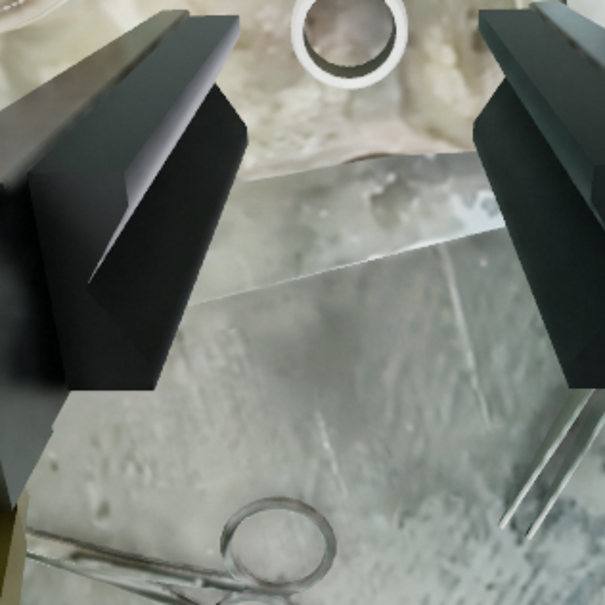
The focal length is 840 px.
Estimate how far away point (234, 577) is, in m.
0.24
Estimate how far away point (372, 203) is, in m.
0.21
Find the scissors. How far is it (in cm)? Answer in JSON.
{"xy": [134, 575], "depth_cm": 23.8}
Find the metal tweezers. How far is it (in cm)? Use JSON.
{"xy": [604, 399], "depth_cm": 21.7}
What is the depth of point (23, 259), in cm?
6.3
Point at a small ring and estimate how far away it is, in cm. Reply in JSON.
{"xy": [345, 75], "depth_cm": 16.6}
